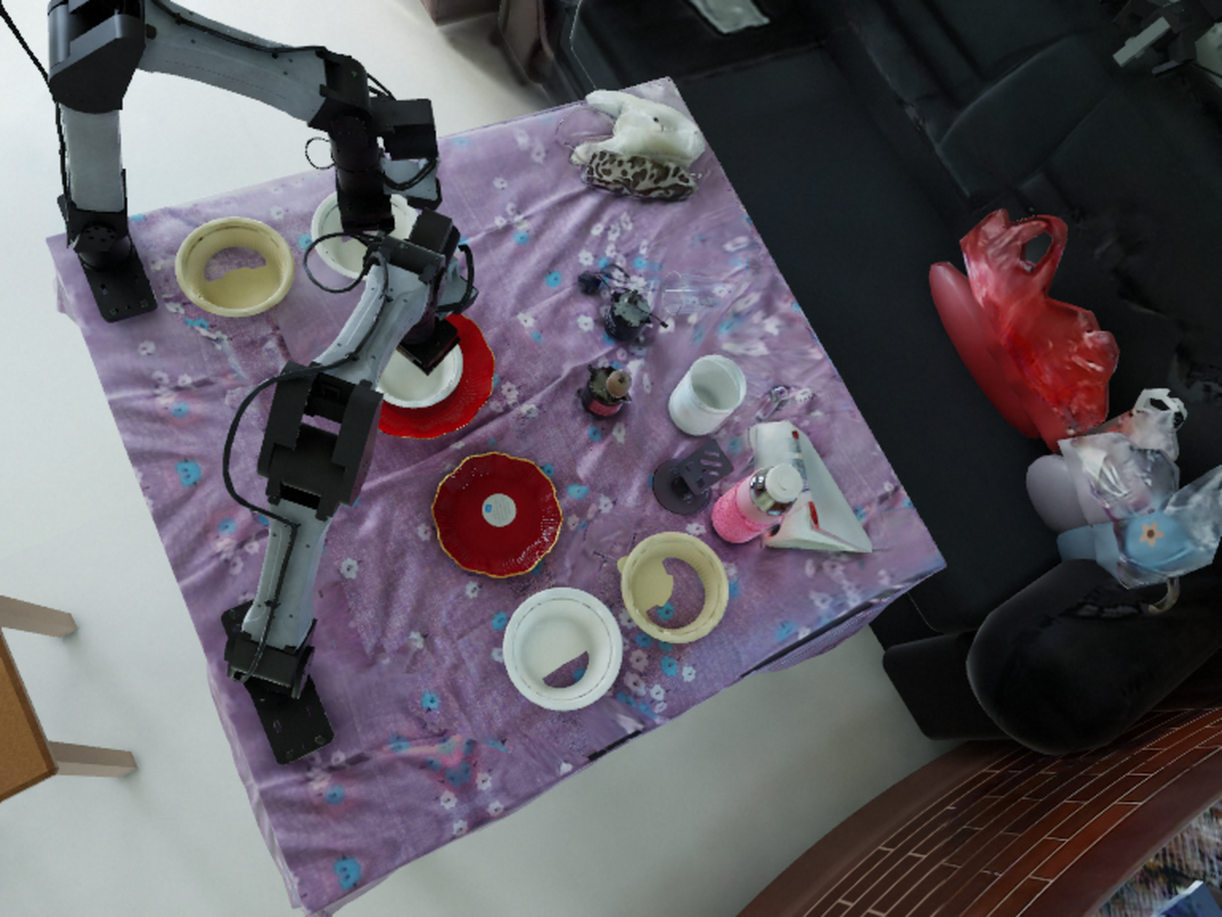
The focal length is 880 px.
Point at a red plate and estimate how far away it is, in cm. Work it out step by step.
Position in the image: (492, 491)
Endpoints: (451, 557), (544, 472)
Span in the image = sqrt((544 - 451)^2 + (557 - 472)^2) = 126 px
Real span: about 17.4 cm
Depth = focal length * real span / span in the image = 880 * 17.4 / 126 = 121.5 cm
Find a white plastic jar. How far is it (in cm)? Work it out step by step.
Position in the image: (708, 392)
Endpoints: (676, 424), (736, 364)
Span in the image = sqrt((736 - 676)^2 + (424 - 364)^2) = 85 px
Real span: about 12.8 cm
Depth = focal length * real span / span in the image = 880 * 12.8 / 85 = 132.5 cm
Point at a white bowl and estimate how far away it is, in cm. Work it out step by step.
Position in the image: (556, 616)
Endpoints: (562, 587), (562, 709)
Span in the image = 709 - 587 = 122 px
Real span: about 15.4 cm
Depth = focal length * real span / span in the image = 880 * 15.4 / 122 = 111.1 cm
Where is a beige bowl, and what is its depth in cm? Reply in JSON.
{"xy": [247, 292], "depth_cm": 123.9}
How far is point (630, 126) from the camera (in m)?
1.431
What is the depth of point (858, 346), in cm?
185.1
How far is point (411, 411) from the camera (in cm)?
123.7
